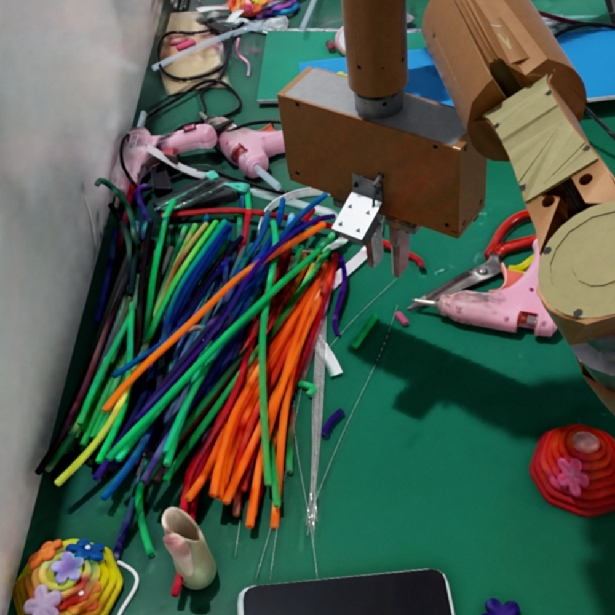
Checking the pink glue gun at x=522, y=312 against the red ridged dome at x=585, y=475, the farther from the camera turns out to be the pink glue gun.
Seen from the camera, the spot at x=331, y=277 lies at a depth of 95 cm.
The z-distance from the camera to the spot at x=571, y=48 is 118 cm.
